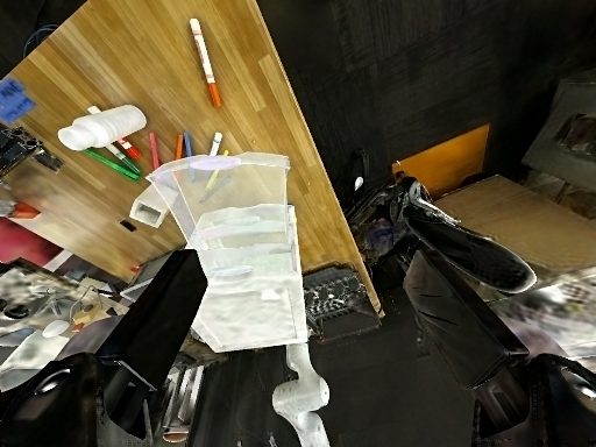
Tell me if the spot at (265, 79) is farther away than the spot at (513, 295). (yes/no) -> no
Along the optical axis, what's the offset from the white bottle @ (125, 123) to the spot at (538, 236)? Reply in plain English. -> Measured from the camera, the spot at (538, 236) sits behind the white bottle @ (125, 123) by 31.2 inches.
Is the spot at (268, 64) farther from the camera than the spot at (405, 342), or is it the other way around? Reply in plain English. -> Comparing how far the spot at (268, 64) and the spot at (405, 342) are from the camera, the farther is the spot at (405, 342).
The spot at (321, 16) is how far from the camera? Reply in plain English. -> The z-distance from the camera to the spot at (321, 16) is 35.7 inches.
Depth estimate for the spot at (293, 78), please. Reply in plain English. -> The distance from the camera to the spot at (293, 78) is 41.0 inches.
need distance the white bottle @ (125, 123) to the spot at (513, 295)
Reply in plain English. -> The Euclidean distance from the white bottle @ (125, 123) to the spot at (513, 295) measures 72.5 inches.
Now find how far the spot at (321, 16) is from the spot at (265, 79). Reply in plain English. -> The distance of the spot at (265, 79) from the spot at (321, 16) is about 32.3 inches.
